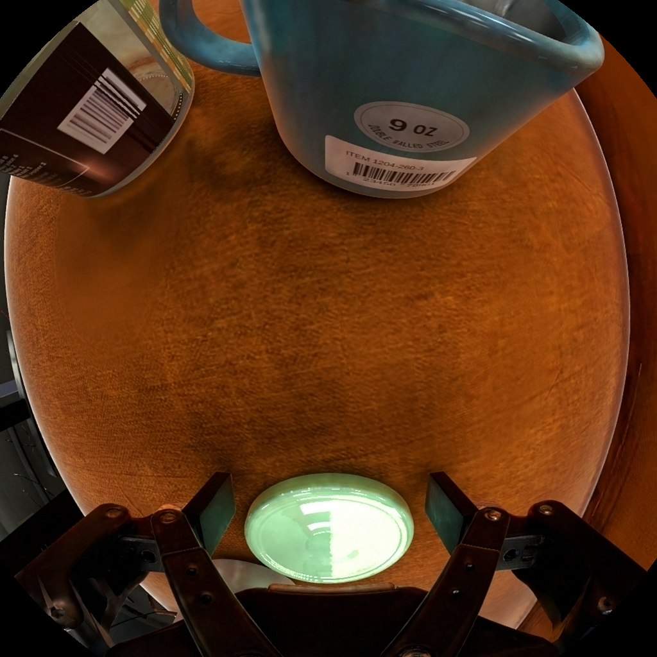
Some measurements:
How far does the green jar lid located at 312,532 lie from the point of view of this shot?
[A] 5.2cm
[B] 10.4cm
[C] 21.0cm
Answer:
B
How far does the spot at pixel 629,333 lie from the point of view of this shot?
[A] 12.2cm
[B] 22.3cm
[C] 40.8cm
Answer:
A
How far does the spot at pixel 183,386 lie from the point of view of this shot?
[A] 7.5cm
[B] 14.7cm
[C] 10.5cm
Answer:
C
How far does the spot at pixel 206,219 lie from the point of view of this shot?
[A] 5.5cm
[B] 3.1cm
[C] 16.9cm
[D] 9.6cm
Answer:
D
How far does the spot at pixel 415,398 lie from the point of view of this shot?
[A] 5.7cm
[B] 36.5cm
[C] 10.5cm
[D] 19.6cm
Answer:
C
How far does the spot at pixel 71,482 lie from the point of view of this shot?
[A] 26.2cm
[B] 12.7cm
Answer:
B
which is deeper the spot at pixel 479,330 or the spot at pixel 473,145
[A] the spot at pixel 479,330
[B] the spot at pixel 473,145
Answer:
A
